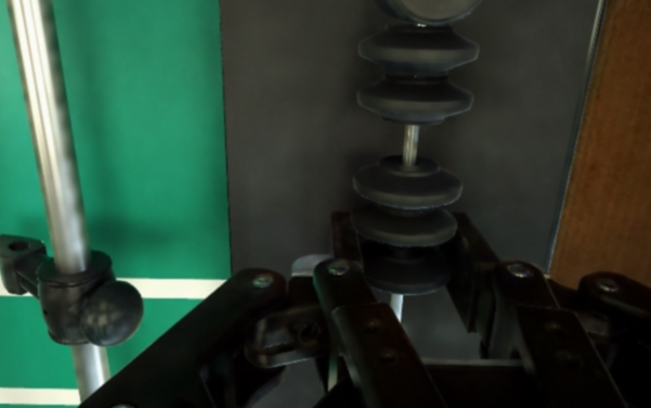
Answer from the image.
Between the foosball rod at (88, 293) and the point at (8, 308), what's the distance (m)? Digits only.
0.149

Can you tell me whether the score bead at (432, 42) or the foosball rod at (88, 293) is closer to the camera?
score bead

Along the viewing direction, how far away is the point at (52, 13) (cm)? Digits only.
18.9

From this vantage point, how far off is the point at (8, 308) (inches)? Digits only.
12.7

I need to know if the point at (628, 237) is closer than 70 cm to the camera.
Nope

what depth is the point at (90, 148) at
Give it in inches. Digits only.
11.2

